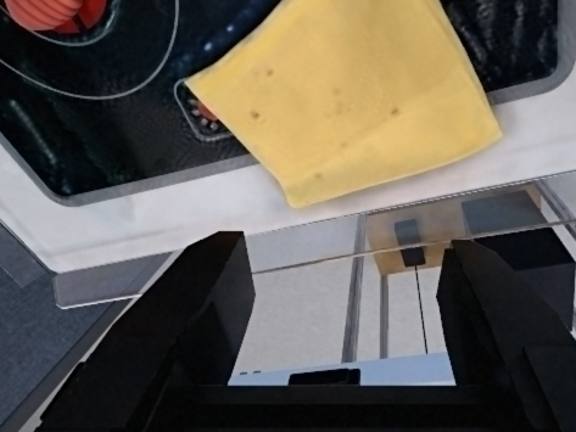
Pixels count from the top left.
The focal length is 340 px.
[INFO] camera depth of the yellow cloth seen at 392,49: 12.3 cm
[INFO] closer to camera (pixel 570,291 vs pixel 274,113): pixel 274,113
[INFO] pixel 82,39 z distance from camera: 16.3 cm
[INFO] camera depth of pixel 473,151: 14.2 cm
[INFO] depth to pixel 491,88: 12.6 cm
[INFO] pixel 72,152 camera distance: 20.2 cm
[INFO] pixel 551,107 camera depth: 12.7 cm
